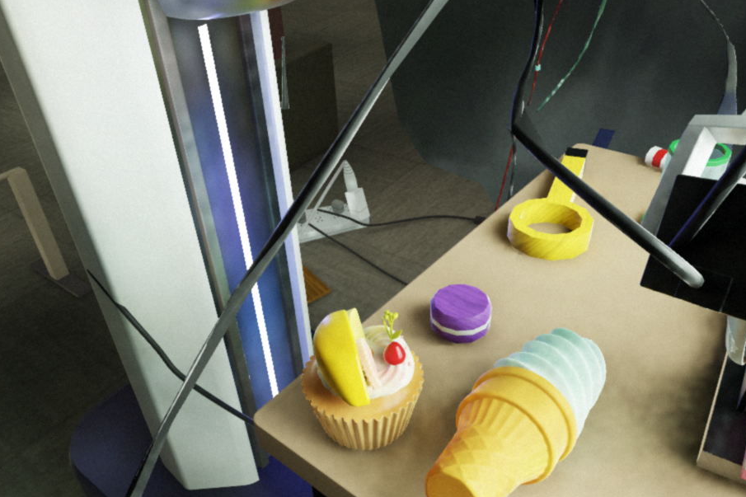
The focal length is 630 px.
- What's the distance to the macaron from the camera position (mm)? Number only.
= 393
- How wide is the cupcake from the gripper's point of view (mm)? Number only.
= 62
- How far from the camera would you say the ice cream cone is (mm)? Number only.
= 288
